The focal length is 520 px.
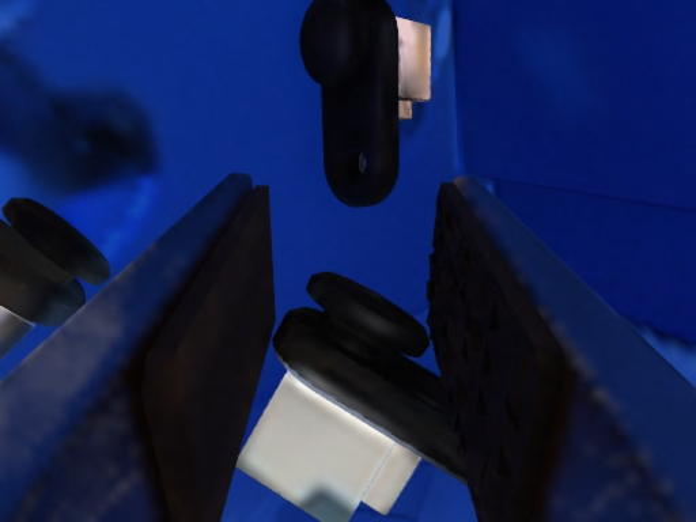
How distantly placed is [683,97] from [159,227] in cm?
12.5

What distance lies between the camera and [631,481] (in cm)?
2.9

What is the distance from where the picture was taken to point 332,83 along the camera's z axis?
12.6cm

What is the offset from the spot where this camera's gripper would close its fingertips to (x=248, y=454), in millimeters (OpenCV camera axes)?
(-16, 31, -5)

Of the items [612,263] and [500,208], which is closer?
[500,208]

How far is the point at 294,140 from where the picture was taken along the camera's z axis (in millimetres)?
144

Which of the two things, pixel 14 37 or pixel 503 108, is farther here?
pixel 503 108

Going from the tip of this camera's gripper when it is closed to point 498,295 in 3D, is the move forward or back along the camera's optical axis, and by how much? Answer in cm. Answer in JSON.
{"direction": "back", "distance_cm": 3.9}

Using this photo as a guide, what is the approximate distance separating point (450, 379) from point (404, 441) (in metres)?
0.012

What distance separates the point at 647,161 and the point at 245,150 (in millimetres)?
102

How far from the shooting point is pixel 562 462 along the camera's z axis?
0.124 ft

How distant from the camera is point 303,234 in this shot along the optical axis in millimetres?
150

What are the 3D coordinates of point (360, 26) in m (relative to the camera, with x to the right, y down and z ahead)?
(0.003, -0.053, 0.117)

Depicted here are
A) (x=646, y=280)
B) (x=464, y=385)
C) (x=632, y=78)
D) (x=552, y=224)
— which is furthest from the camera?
(x=552, y=224)

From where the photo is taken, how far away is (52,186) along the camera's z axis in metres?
0.110

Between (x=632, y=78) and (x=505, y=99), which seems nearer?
(x=632, y=78)

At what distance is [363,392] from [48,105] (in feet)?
0.292

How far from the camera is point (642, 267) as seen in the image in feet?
0.513

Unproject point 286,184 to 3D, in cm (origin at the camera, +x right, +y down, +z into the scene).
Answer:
(-1.7, -2.1, 14.4)

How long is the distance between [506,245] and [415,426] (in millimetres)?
31

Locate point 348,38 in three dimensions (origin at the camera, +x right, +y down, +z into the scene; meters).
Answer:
(0.000, -0.051, 0.119)

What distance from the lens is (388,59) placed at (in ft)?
0.405

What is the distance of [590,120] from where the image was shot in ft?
0.451

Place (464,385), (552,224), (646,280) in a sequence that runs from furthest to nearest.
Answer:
1. (552,224)
2. (646,280)
3. (464,385)

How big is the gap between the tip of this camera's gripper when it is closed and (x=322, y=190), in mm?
69

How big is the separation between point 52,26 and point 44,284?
0.054m

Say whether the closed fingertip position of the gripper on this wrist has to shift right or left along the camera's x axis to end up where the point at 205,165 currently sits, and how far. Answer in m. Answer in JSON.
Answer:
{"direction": "left", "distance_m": 0.036}
